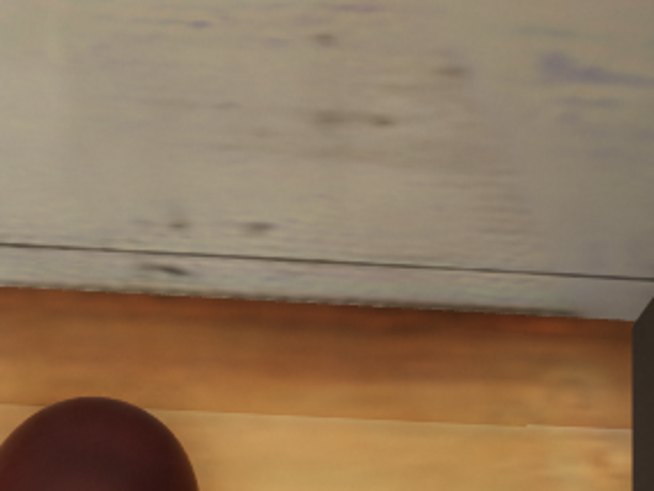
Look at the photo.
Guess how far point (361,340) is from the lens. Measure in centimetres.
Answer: Roughly 24.7 centimetres.
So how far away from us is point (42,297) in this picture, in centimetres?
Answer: Roughly 24.5 centimetres.
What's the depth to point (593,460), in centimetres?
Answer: Roughly 24.3 centimetres.
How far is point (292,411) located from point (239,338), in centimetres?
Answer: Roughly 1.3 centimetres.
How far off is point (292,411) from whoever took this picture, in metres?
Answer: Roughly 0.242 metres.
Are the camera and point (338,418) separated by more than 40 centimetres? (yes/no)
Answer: No.
